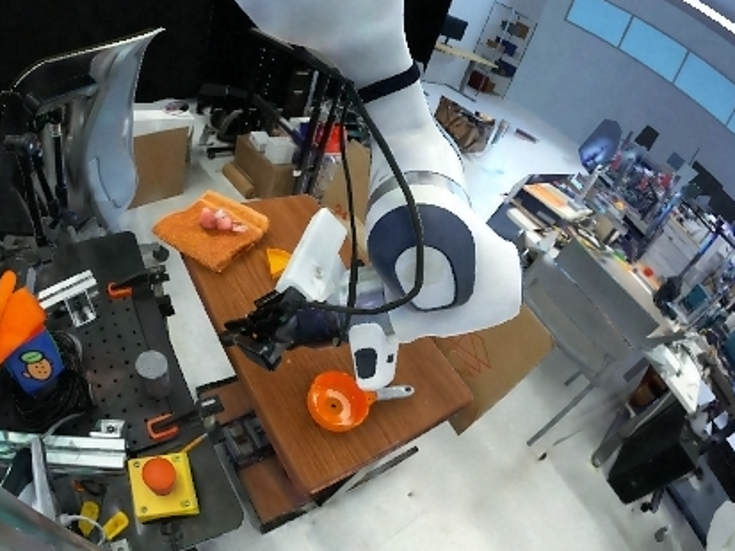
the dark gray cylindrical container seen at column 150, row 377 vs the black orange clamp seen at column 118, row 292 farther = the black orange clamp
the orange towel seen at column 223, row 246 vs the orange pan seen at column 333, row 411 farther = the orange towel
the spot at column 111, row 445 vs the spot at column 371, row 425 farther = the spot at column 371, row 425
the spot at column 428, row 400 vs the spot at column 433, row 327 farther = the spot at column 428, row 400
